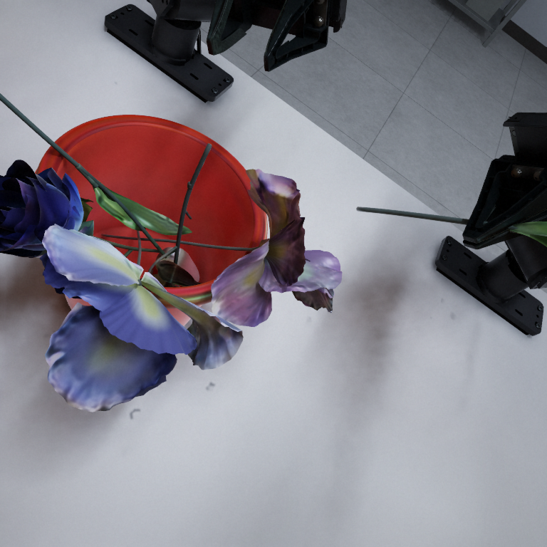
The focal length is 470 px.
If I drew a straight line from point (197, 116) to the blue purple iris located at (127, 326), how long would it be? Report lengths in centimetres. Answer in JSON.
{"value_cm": 49.2}
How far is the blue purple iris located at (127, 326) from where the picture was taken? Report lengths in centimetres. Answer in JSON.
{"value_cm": 28.6}
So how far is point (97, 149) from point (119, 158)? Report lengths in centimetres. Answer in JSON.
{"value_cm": 3.1}
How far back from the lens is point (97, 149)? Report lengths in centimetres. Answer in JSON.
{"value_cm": 43.3}
